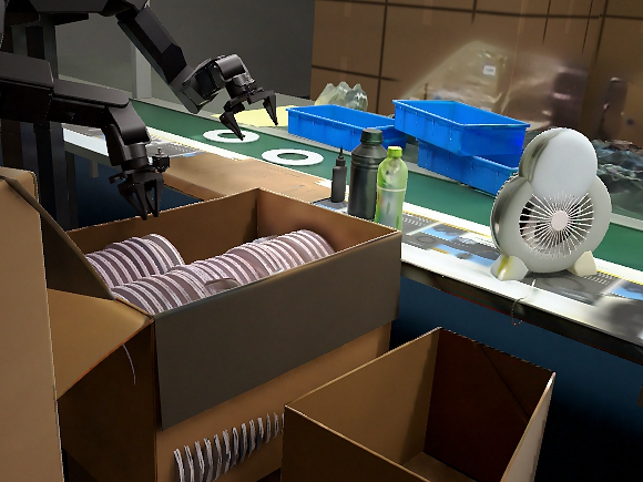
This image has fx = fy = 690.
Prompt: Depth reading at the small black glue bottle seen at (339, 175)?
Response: 1.76 m.

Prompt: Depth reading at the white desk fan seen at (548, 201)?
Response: 1.34 m.

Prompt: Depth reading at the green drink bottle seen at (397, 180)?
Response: 1.49 m.

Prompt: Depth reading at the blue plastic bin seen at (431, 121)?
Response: 2.06 m.

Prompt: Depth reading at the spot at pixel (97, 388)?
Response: 1.20 m.

